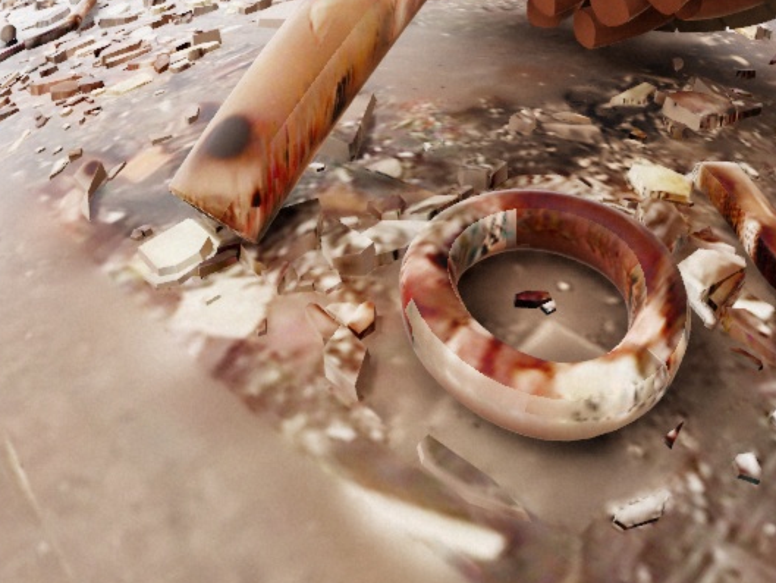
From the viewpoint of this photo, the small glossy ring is eight centimetres away.
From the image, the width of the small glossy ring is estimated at three centimetres.
